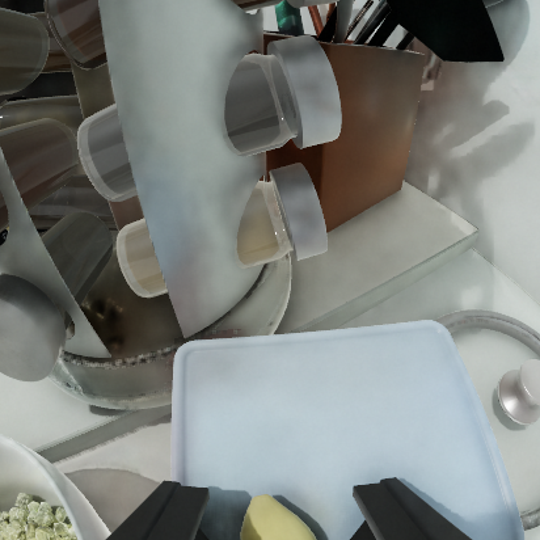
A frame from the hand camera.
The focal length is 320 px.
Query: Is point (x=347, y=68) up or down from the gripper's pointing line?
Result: up
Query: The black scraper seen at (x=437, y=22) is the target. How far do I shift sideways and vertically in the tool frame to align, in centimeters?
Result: 11.5 cm to the right, then 25.6 cm up
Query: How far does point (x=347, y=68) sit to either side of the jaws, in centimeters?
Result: 4.6 cm to the right
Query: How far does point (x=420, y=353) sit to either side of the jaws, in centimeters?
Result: 5.5 cm to the right
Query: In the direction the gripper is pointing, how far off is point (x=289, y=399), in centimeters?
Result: 3.2 cm
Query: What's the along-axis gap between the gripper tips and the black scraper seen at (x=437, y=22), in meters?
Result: 0.048 m
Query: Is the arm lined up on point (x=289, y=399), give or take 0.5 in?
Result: nope
